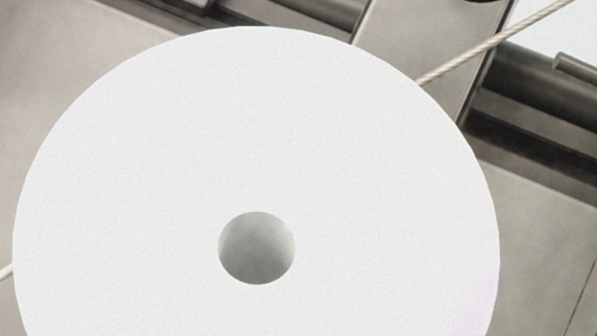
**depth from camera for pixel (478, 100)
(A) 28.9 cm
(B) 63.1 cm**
B

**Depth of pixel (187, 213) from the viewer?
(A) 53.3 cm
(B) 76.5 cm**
A

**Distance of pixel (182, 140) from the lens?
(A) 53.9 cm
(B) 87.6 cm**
A

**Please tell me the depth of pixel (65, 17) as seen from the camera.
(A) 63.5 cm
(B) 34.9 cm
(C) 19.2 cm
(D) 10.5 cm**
A

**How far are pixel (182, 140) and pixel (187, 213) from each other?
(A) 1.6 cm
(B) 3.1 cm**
A

